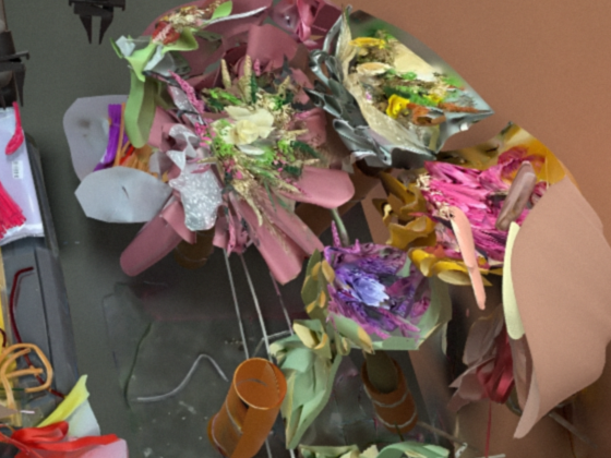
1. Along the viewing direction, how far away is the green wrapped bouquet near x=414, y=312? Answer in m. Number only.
1.77
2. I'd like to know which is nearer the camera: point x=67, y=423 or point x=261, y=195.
point x=67, y=423
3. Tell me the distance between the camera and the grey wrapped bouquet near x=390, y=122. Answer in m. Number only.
1.66
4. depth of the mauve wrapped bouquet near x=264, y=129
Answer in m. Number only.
1.90
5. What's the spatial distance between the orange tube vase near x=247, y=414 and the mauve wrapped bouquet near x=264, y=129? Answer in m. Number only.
0.57
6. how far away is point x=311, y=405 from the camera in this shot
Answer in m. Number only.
1.90
